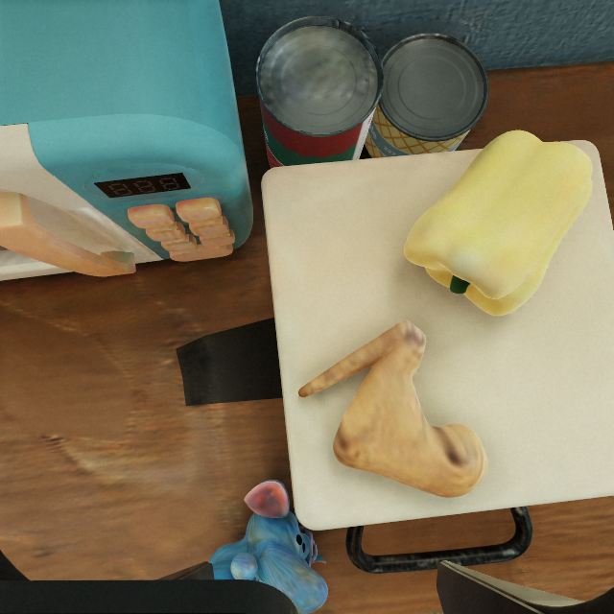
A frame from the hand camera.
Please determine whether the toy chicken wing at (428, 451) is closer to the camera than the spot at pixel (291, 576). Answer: yes
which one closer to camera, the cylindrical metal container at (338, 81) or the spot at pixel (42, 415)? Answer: the cylindrical metal container at (338, 81)
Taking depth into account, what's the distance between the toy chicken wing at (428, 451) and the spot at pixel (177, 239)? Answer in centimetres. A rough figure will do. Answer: 15 cm
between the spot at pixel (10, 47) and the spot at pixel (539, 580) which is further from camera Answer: the spot at pixel (539, 580)
